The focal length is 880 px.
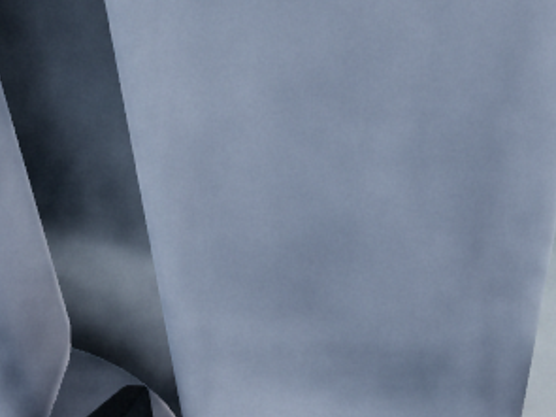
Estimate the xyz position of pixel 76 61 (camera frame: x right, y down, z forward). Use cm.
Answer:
(-2.4, -1.8, 10.8)

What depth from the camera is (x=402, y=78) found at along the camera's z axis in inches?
2.78

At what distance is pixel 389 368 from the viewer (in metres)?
0.092

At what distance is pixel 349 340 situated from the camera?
0.090m

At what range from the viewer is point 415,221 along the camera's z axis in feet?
0.261

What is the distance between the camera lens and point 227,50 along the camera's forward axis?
0.230 ft

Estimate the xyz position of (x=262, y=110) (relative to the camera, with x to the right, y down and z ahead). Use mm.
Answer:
(-1, -8, 73)

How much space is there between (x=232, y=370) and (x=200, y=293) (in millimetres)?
11

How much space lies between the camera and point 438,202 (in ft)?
0.256

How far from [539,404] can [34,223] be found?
9.8 centimetres

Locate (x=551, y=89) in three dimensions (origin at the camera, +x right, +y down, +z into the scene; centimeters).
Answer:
(2.3, -1.0, 7.1)

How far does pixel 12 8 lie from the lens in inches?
4.07

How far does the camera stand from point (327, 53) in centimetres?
7.0

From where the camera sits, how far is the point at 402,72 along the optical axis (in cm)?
7.0
